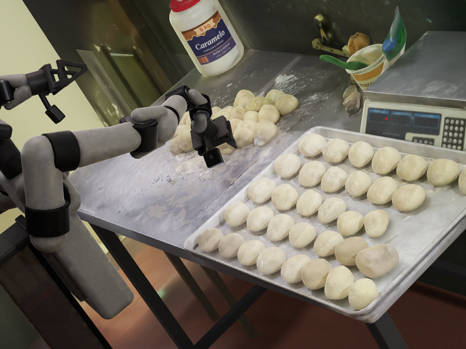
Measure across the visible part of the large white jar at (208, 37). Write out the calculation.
Real span ≈ 22.8 cm
Endpoints: (191, 6), (227, 70)
Span in the image = √((227 − 191)² + (70 − 6)²) = 73 px
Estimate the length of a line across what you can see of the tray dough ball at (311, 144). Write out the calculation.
Real span ≈ 6.7 cm
Endpoints: (300, 152), (323, 137)
Span in the image = √((323 − 300)² + (152 − 137)²) = 27 px
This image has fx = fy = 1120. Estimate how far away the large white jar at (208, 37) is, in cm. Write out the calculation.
Distance = focal length × real span ÷ span in the image = 1120 × 22.8 ÷ 73 = 349.8 cm
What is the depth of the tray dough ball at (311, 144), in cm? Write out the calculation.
Distance = focal length × real span ÷ span in the image = 1120 × 6.7 ÷ 27 = 277.9 cm
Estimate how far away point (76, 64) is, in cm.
274.4
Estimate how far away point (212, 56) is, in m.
3.390
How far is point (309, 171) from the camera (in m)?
2.576
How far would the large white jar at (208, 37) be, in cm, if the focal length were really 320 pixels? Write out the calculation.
Distance = focal length × real span ÷ span in the image = 320 × 22.8 ÷ 73 = 99.9 cm
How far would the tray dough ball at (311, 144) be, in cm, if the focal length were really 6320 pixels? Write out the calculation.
Distance = focal length × real span ÷ span in the image = 6320 × 6.7 ÷ 27 = 1568.3 cm
